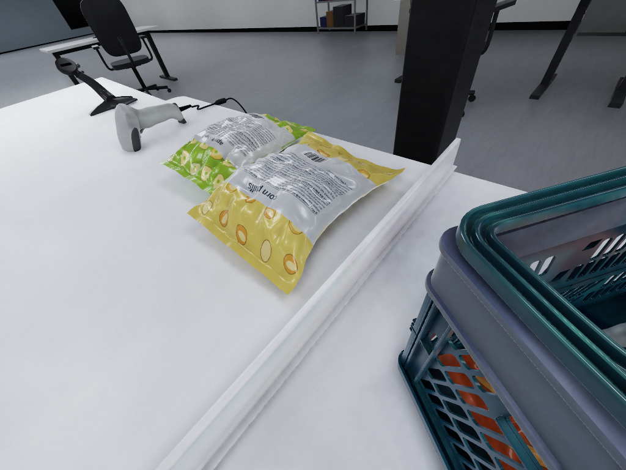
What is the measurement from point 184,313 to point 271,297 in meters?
0.09

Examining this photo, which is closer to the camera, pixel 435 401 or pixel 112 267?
pixel 435 401

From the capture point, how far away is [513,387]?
0.08m

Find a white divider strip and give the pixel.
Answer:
[244,403]

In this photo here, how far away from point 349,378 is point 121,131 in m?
0.66

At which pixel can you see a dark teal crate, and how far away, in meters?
[536,334], 0.065 meters

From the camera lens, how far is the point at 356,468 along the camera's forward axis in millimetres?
167

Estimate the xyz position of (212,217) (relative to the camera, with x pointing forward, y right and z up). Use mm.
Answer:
(319, -129, 22)

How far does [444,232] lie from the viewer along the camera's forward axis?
0.10m

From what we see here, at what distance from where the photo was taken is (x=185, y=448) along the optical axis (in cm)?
14.9

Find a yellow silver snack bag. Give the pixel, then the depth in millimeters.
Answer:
[312, 185], 279 millimeters

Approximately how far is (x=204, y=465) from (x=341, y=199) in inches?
10.05

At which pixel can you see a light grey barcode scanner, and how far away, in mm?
(150, 115), 576 mm

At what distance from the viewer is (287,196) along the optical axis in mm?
268

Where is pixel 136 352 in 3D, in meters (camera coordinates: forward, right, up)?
(0.241, -0.172, -0.114)

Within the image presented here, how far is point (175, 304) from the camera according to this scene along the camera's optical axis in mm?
273

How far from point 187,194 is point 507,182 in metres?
1.73

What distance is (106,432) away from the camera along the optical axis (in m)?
0.20

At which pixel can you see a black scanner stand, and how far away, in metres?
(72, 69), 0.887 metres

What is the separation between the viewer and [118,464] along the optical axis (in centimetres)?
18.4

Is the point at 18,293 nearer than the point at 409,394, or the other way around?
the point at 409,394

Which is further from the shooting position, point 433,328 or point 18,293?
point 18,293
